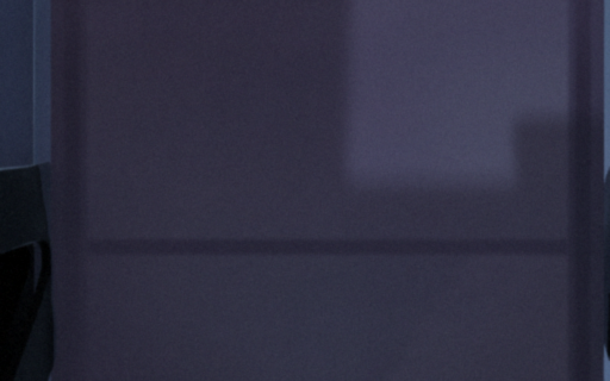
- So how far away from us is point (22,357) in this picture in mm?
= 78
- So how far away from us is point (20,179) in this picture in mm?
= 80
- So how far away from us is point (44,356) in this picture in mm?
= 84
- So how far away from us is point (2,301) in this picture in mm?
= 82
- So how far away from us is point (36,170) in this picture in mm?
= 85
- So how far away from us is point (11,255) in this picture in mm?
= 86
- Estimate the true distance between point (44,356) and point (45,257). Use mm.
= 12
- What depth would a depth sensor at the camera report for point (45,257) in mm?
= 86
